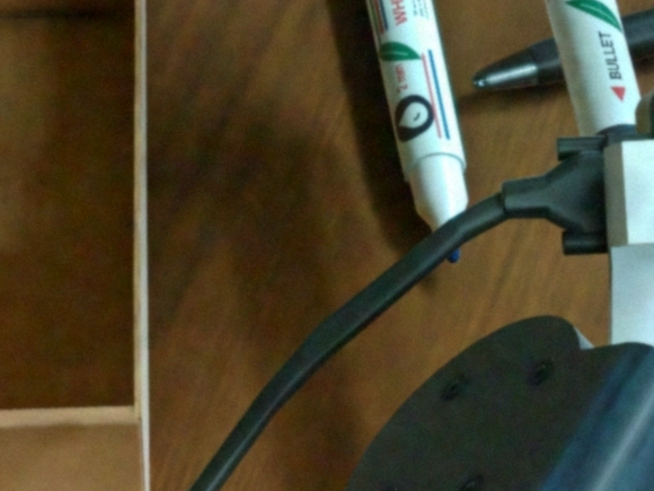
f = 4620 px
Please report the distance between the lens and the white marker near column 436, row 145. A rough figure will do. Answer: 111 centimeters.
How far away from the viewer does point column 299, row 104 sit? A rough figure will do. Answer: 114 centimeters.
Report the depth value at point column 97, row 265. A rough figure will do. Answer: 111 centimeters.
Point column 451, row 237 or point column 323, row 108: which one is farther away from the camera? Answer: Point column 323, row 108.
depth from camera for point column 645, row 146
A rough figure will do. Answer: 85 centimeters.
